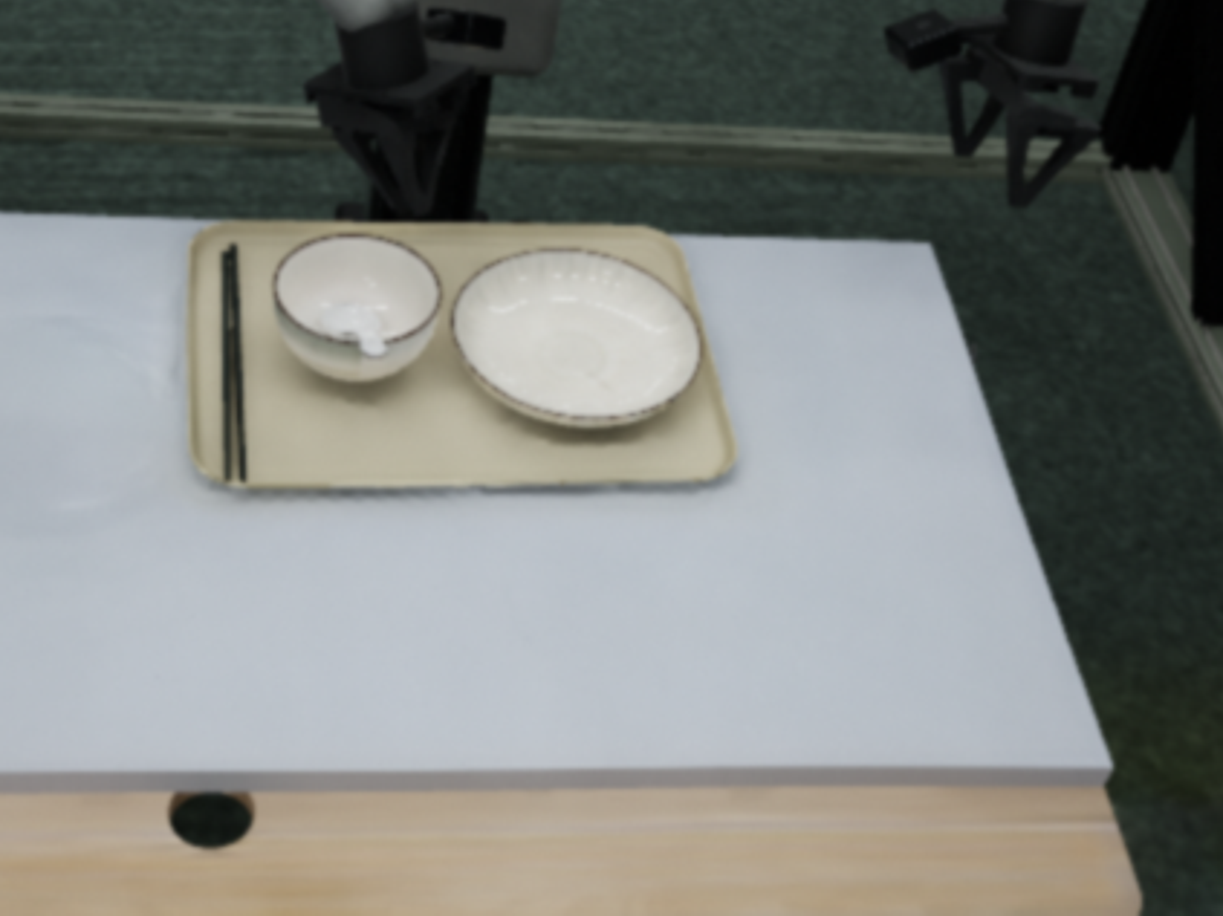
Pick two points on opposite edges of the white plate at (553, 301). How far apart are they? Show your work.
Real size ≈ 18.0 cm
Edge pixels: (454, 338), (702, 338)
Apparent size = 702 - 454 = 248 px
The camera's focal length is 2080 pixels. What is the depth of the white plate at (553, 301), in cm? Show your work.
Distance = focal length * real size / apparent size = 2080 * 18.0 / 248 = 151.0 cm
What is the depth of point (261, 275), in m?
1.538
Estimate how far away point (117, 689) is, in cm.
125.4
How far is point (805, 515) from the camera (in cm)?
143.3
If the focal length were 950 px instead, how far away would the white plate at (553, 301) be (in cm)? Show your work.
Distance = focal length * real size / apparent size = 950 * 18.0 / 248 = 69.0 cm
